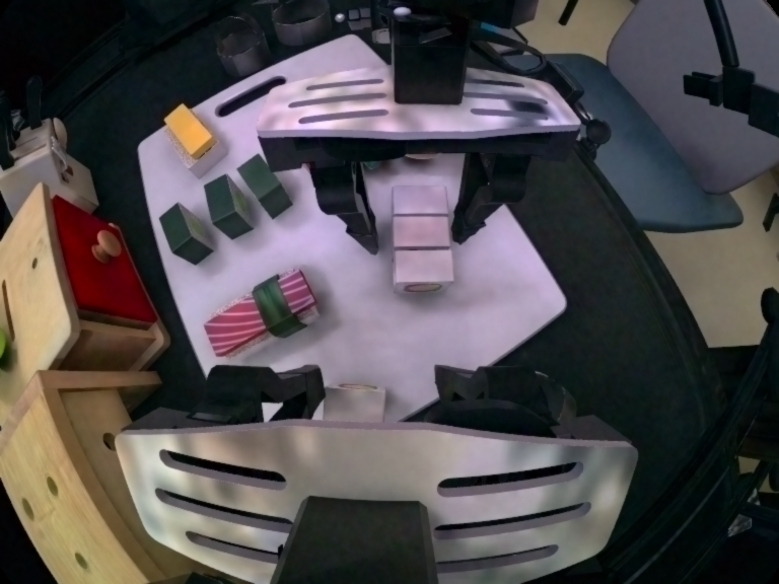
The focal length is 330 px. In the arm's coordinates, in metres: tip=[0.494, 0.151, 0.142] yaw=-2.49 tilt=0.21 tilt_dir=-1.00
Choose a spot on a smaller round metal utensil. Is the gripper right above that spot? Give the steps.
Smaller round metal utensil: at (249, 65)
Spot straight below the gripper: (381, 373)
Gap right in the image ~ -0.148 m
Gap up in the image ~ 0.307 m
Image right, in the arm's axes = (cos(yaw), sin(yaw)) = (cos(-2.49), sin(-2.49)) = (-0.795, -0.606)
Image up, in the arm's axes = (-sin(yaw), cos(yaw)) = (0.606, -0.795)
Move = gap right * image right + gap up * image up = -0.148 * (-0.795, -0.606) + 0.307 * (0.606, -0.795) = (0.304, -0.154) m
Target = tip + move = (0.494, 0.151) + (0.304, -0.154) = (0.798, -0.003) m
Length of the move = sqrt(0.304**2 + (-0.154)**2) = 0.341 m
Lined up (within 0.02 m)? 0.341 >= 0.02, so no
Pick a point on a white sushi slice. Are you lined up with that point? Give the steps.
White sushi slice: at (427, 270)
Spot straight below the gripper: (381, 373)
Gap right in the image ~ 0.028 m
Gap up in the image ~ 0.065 m
Image right, in the arm's axes = (cos(yaw), sin(yaw)) = (cos(-2.49), sin(-2.49)) = (-0.795, -0.606)
Image up, in the arm's axes = (-sin(yaw), cos(yaw)) = (0.606, -0.795)
Move = gap right * image right + gap up * image up = 0.028 * (-0.795, -0.606) + 0.065 * (0.606, -0.795) = (0.017, -0.069) m
Target = tip + move = (0.494, 0.151) + (0.017, -0.069) = (0.511, 0.082) m
Length of the move = sqrt(0.017**2 + (-0.069)**2) = 0.071 m
Lined up (within 0.02 m)? 0.071 >= 0.02, so no
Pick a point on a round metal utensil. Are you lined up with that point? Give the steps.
Round metal utensil: at (297, 39)
Spot straight below the gripper: (381, 373)
Gap right in the image ~ -0.101 m
Gap up in the image ~ 0.350 m
Image right, in the arm's axes = (cos(yaw), sin(yaw)) = (cos(-2.49), sin(-2.49)) = (-0.795, -0.606)
Image up, in the arm's axes = (-sin(yaw), cos(yaw)) = (0.606, -0.795)
Move = gap right * image right + gap up * image up = -0.101 * (-0.795, -0.606) + 0.350 * (0.606, -0.795) = (0.292, -0.217) m
Target = tip + move = (0.494, 0.151) + (0.292, -0.217) = (0.786, -0.066) m
Length of the move = sqrt(0.292**2 + (-0.217)**2) = 0.364 m
Lined up (within 0.02 m)? 0.364 >= 0.02, so no
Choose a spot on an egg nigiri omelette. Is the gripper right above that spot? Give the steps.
Egg nigiri omelette: at (202, 138)
Spot straight below the gripper: (381, 373)
Gap right in the image ~ -0.154 m
Gap up in the image ~ 0.183 m
Image right, in the arm's axes = (cos(yaw), sin(yaw)) = (cos(-2.49), sin(-2.49)) = (-0.795, -0.606)
Image up, in the arm's axes = (-sin(yaw), cos(yaw)) = (0.606, -0.795)
Move = gap right * image right + gap up * image up = -0.154 * (-0.795, -0.606) + 0.183 * (0.606, -0.795) = (0.233, -0.052) m
Target = tip + move = (0.494, 0.151) + (0.233, -0.052) = (0.727, 0.099) m
Length of the move = sqrt(0.233**2 + (-0.052)**2) = 0.239 m
Lined up (within 0.02 m)? 0.239 >= 0.02, so no
